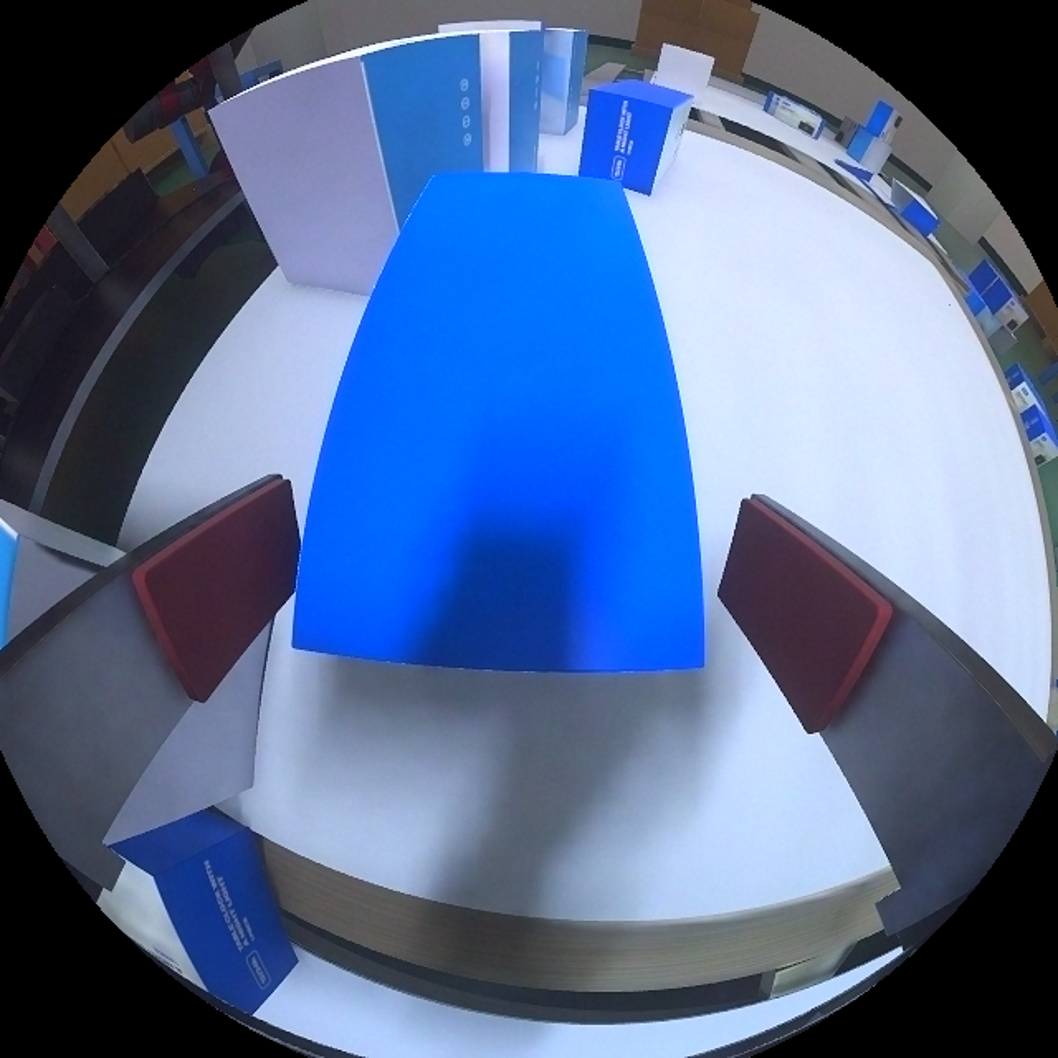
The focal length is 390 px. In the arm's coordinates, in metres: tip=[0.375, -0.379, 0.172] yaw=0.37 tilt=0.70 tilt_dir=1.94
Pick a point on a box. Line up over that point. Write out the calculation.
Box: pixel (630, 131)
Spot straight below the gripper: (513, 594)
Gap right in the picture ~ 0.077 m
Gap up in the picture ~ 0.364 m
Picture right, in the arm's axes = (cos(yaw), sin(yaw)) = (cos(0.37), sin(0.37)) = (0.932, 0.362)
Picture up, in the arm's axes = (-sin(yaw), cos(yaw)) = (-0.362, 0.932)
Move = gap right * picture right + gap up * picture up = 0.077 * (0.932, 0.362) + 0.364 * (-0.362, 0.932) = (-0.060, 0.367) m
Goal = tip + move = (0.375, -0.379) + (-0.060, 0.367) = (0.315, -0.012) m
Distance to move = sqrt((-0.060)**2 + 0.367**2) = 0.372 m
Already lined up (within 0.02 m)? 0.372 >= 0.02, so no
